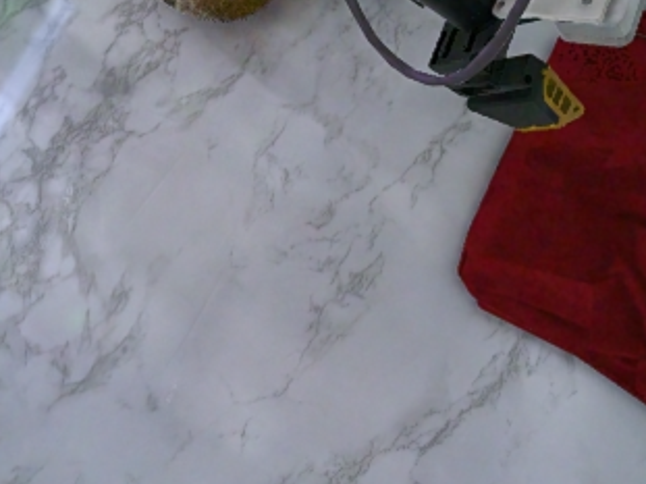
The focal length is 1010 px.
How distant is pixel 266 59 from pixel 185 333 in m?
0.221

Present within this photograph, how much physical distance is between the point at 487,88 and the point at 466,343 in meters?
0.209

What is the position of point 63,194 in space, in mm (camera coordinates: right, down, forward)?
(-200, -37, 767)

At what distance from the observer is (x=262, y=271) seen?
0.762m

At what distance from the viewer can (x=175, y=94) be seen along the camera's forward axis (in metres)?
0.779

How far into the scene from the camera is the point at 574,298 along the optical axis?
758mm

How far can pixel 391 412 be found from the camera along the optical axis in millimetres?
750

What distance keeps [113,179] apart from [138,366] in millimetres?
144

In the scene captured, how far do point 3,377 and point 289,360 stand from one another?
216 mm

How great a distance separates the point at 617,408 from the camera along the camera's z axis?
754 mm

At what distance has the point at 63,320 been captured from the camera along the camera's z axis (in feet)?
2.471

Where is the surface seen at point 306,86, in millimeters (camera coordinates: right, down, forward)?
(-13, -120, 782)

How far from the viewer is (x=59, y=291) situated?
0.756 m

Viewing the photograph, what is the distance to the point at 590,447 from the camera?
0.750 metres

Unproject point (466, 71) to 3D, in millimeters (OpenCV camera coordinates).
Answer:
(77, -92, 553)

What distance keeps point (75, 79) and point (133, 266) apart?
0.156 metres

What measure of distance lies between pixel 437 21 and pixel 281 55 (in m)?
0.123

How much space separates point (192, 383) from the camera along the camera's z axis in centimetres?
74.9
